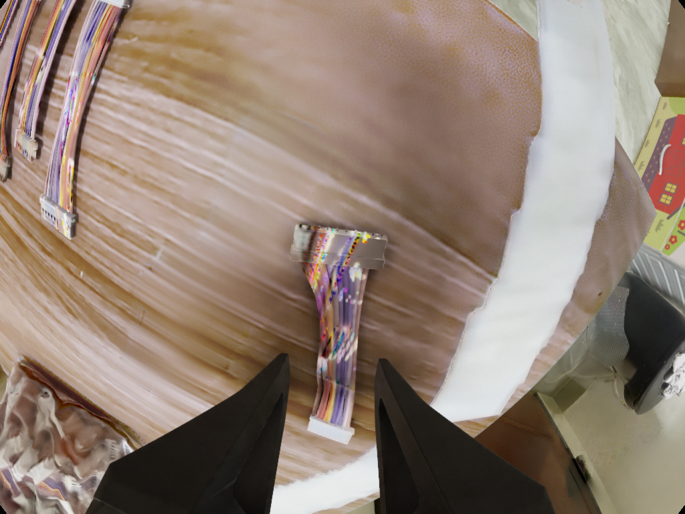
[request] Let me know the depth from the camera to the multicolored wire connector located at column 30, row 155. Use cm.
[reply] 7.1 cm.
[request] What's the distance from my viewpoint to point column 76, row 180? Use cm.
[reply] 8.3 cm.
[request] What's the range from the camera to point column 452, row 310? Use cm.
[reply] 10.4 cm.
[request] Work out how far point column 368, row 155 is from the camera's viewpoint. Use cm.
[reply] 8.3 cm.
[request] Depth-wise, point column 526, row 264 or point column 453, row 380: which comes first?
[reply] Point column 526, row 264.
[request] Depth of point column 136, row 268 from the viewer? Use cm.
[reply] 9.8 cm.
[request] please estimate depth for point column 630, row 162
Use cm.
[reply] 7.8 cm.
